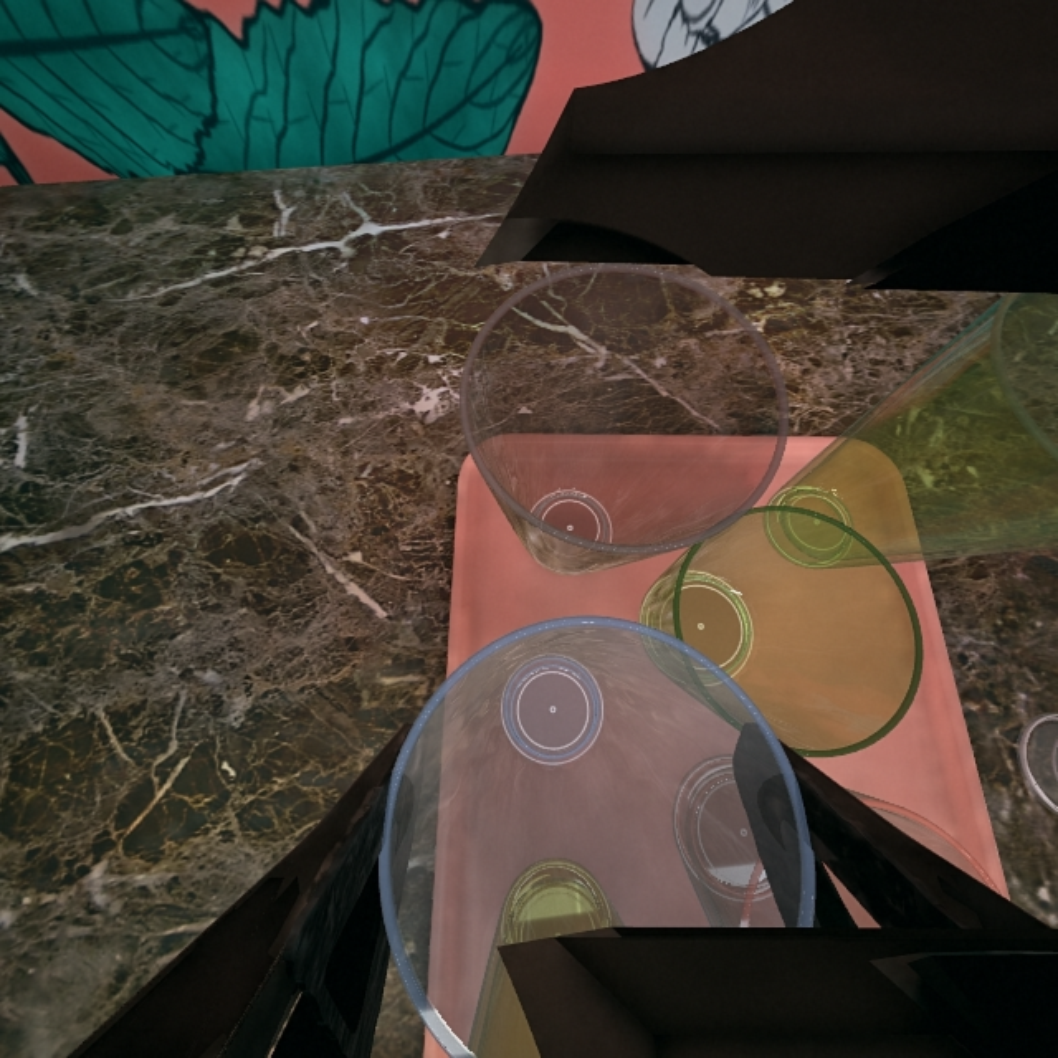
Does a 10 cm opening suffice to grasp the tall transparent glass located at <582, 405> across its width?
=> Yes
